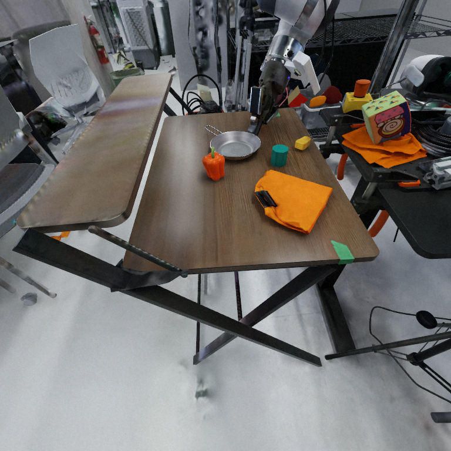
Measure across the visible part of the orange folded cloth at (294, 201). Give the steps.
Real size ~ 14.2 cm
Edges: (255, 187), (321, 212)
Size in pixels = sqrt((321 - 255)**2 + (212 - 187)**2) = 71 px
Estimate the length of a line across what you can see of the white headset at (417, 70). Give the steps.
Real size ~ 10.9 cm
Edges: (415, 95), (419, 56)
Size in pixels = sqrt((419 - 415)**2 + (95 - 56)**2) = 39 px
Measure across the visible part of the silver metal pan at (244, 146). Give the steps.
Real size ~ 13.4 cm
Edges: (210, 141), (258, 148)
Size in pixels = sqrt((258 - 210)**2 + (148 - 141)**2) = 49 px
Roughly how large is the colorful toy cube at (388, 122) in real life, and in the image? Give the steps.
Real size ~ 10.5 cm
Edges: (380, 97), (394, 138)
Size in pixels = sqrt((394 - 380)**2 + (138 - 97)**2) = 43 px
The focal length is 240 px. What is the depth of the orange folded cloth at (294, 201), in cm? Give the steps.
Distance = focal length * real size / size in pixels = 240 * 14.2 / 71 = 48.0 cm
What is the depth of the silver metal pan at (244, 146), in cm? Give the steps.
Distance = focal length * real size / size in pixels = 240 * 13.4 / 49 = 65.6 cm
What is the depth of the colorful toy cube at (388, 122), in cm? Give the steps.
Distance = focal length * real size / size in pixels = 240 * 10.5 / 43 = 58.6 cm
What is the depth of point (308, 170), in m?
0.572
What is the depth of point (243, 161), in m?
0.613
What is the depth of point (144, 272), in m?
0.399
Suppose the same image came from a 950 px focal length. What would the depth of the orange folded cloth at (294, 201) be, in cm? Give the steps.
Distance = focal length * real size / size in pixels = 950 * 14.2 / 71 = 190.0 cm
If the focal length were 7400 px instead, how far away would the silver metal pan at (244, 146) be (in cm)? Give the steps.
Distance = focal length * real size / size in pixels = 7400 * 13.4 / 49 = 2023.7 cm
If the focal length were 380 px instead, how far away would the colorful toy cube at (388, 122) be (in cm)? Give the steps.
Distance = focal length * real size / size in pixels = 380 * 10.5 / 43 = 92.8 cm
